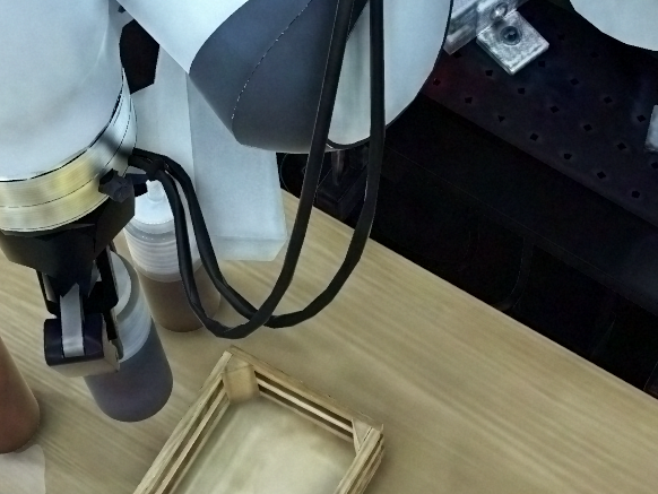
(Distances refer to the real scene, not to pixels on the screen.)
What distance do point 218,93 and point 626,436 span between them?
535 millimetres

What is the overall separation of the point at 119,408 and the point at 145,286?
113mm

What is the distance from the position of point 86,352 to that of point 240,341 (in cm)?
33.2

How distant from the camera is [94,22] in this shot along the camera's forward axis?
570 mm

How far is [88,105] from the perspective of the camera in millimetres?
602

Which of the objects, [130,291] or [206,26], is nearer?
[206,26]

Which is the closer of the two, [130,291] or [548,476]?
[130,291]

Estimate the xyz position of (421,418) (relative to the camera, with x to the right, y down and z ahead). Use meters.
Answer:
(0.060, 0.111, 1.012)

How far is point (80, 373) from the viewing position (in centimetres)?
75.3

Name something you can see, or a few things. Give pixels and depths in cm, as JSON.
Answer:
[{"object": "sauce bottle", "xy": [3, 401], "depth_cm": 94.5}]

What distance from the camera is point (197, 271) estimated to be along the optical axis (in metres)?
0.974

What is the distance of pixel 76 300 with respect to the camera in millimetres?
717

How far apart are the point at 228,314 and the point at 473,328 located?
6.41 inches

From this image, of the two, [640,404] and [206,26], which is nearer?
[206,26]

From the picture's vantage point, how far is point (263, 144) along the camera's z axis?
1.861 ft

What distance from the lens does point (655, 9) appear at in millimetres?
971

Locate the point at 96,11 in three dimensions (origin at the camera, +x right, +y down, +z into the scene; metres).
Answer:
(-0.084, -0.085, 0.570)

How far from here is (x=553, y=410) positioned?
3.318ft
